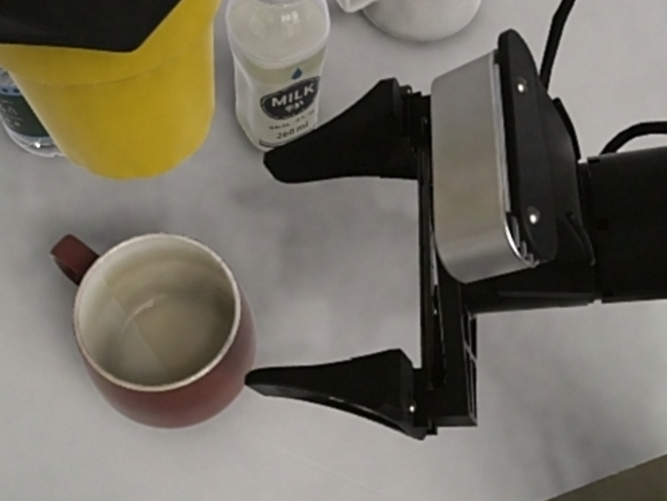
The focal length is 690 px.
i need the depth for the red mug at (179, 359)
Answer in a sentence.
In this image, the depth of the red mug at (179, 359) is roughly 39.5cm.
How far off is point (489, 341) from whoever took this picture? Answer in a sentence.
The picture puts point (489, 341) at a depth of 42.3cm.
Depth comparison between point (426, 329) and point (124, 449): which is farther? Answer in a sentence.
Of the two, point (426, 329) and point (124, 449), the farther is point (124, 449).
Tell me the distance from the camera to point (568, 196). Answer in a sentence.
The z-distance from the camera to point (568, 196) is 22.6cm.
